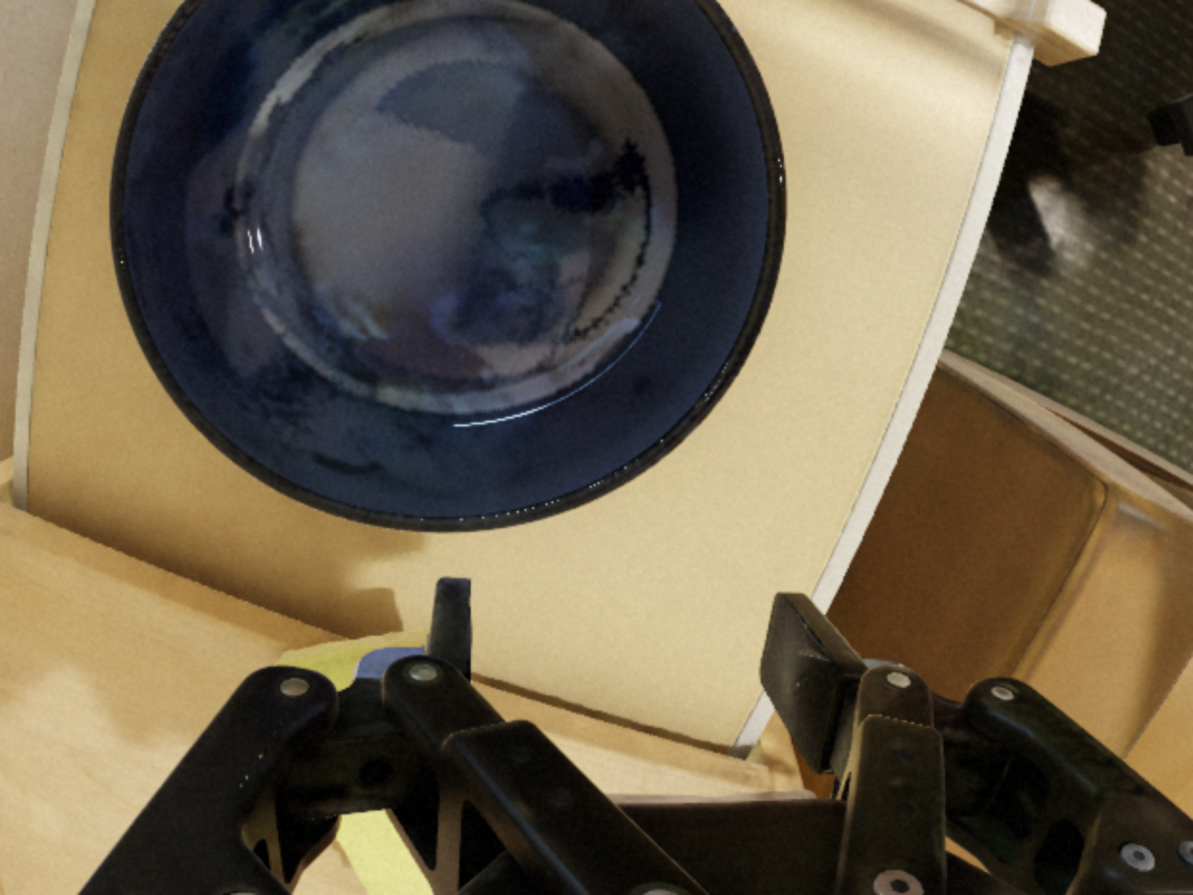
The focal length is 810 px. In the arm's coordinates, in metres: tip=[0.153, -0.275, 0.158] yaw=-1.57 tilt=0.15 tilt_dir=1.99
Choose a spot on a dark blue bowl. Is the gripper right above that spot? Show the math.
Dark blue bowl: at (312, 179)
Going straight down, the gripper lands at: (617, 443)
Error right in the image ≈ -0.110 m
Error up in the image ≈ 0.087 m
Image right, in the arm's axes = (cos(yaw), sin(yaw)) = (cos(-1.57), sin(-1.57)) = (0.001, -1.000)
Image up, in the arm's axes = (-sin(yaw), cos(yaw)) = (1.000, 0.001)
Move = error right × image right + error up × image up = -0.110 × (0.001, -1.000) + 0.087 × (1.000, 0.001) = (0.087, 0.110) m
New position = tip + move = (0.153, -0.275) + (0.087, 0.110) = (0.240, -0.165) m
Distance to move = √(0.087² + 0.110²) = 0.140 m
Lined up (within 0.02 m)? 0.140 ≥ 0.02, so no
